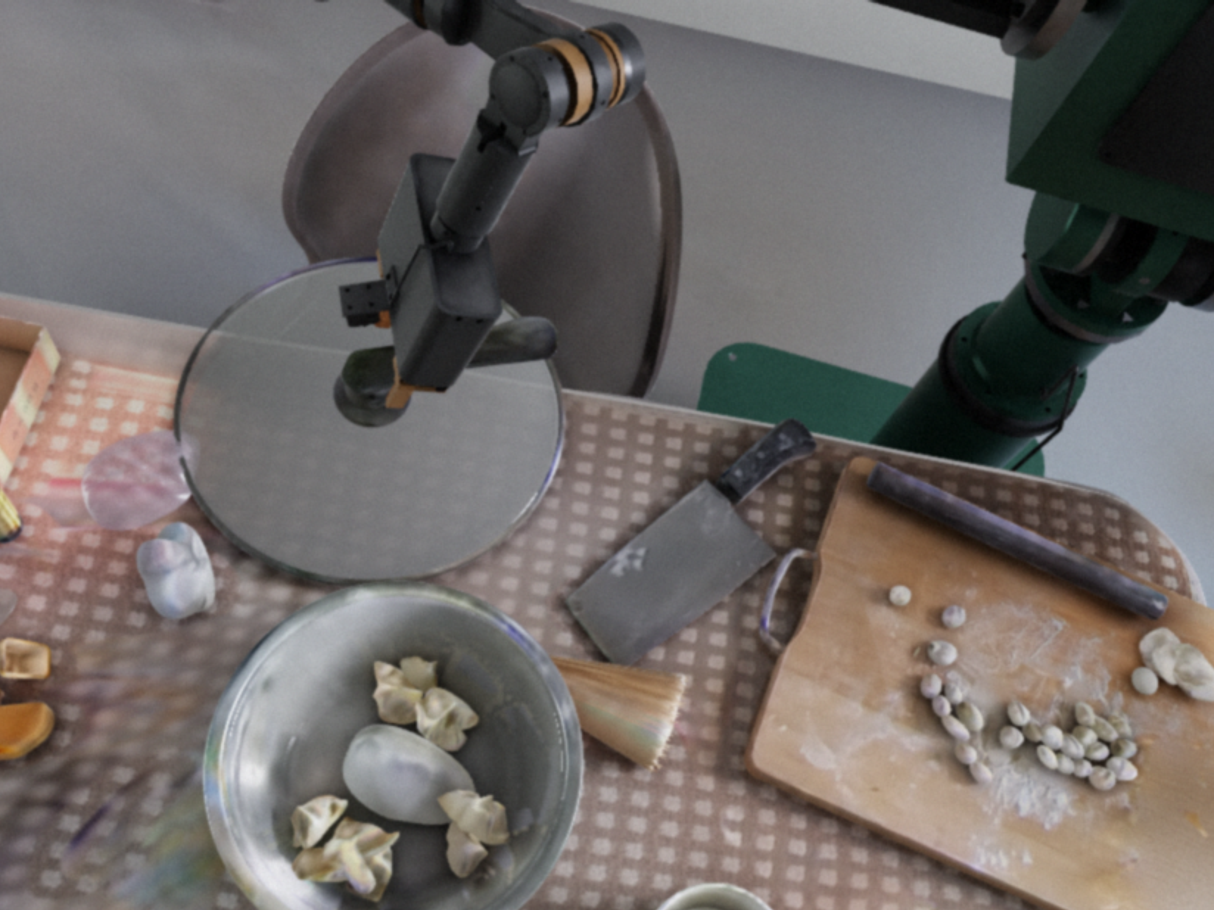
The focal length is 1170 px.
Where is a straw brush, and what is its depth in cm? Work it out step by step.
Location: (631, 728)
Edge pixels: (607, 744), (619, 664)
Span in pixels = sqrt((619 - 607)^2 + (744 - 664)^2) = 81 px
True span: about 6.0 cm
Distance = focal length * true span / span in pixels = 1170 * 6.0 / 81 = 86.7 cm
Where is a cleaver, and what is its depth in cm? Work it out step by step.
Location: (710, 561)
Edge pixels: (674, 505), (740, 584)
Span in pixels = sqrt((740 - 674)^2 + (584 - 505)^2) = 103 px
True span: about 8.6 cm
Distance = focal length * true span / span in pixels = 1170 * 8.6 / 103 = 97.7 cm
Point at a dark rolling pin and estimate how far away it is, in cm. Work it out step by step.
Location: (1149, 604)
Edge pixels: (870, 472), (1164, 611)
Span in pixels = sqrt((1164 - 870)^2 + (611 - 472)^2) = 325 px
True span: about 26.6 cm
Distance = focal length * true span / span in pixels = 1170 * 26.6 / 325 = 95.8 cm
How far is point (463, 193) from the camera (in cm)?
75.6
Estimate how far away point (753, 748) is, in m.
0.895
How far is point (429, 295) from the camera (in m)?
0.781
